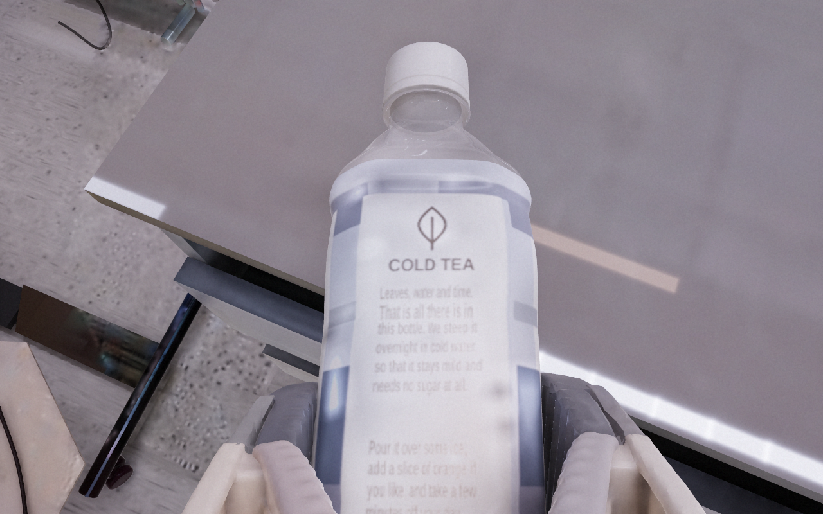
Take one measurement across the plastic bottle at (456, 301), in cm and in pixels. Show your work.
Real size ≈ 5.9 cm
Edges: (324, 301), (538, 301)
Size in the image = 538 − 324 = 214 px
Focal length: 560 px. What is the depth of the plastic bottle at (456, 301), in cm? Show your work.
Distance from the camera = focal length × real size / size in the image = 560 × 5.9 / 214 = 15.4 cm
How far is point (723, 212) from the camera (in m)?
0.28
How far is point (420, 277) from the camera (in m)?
0.15
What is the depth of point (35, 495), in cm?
74.9
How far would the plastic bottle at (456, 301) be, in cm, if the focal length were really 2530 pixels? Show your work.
Distance from the camera = focal length × real size / size in the image = 2530 × 5.9 / 214 = 69.8 cm
